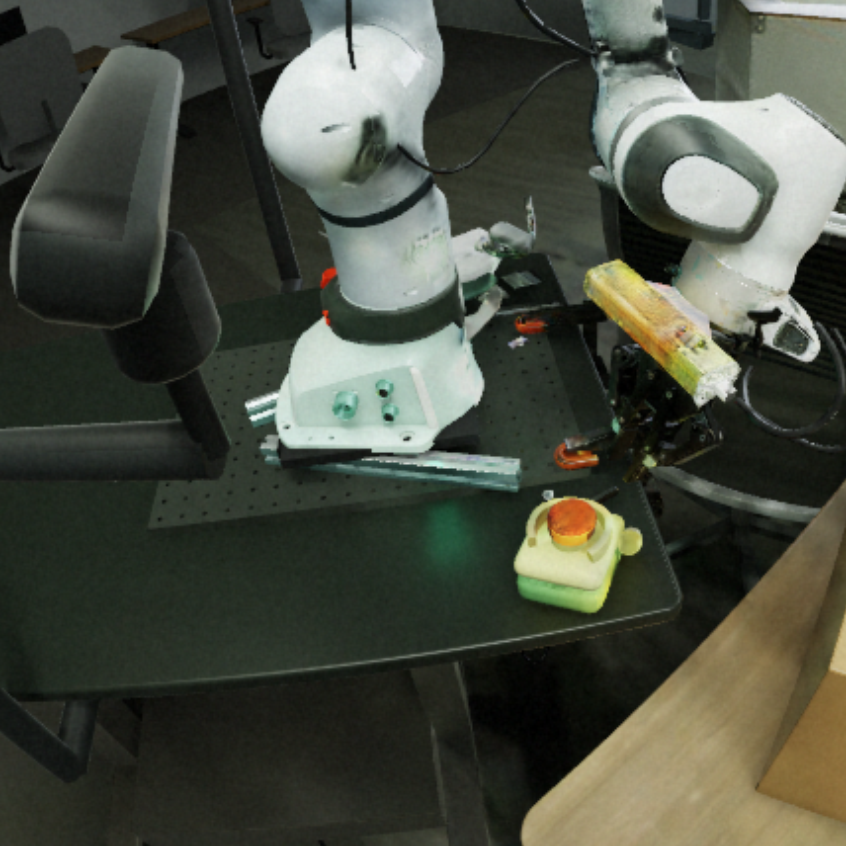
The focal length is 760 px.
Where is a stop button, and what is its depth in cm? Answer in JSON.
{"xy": [580, 580], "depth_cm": 58.6}
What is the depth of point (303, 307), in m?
1.043
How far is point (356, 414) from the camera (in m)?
0.738
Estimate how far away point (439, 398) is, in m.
0.726
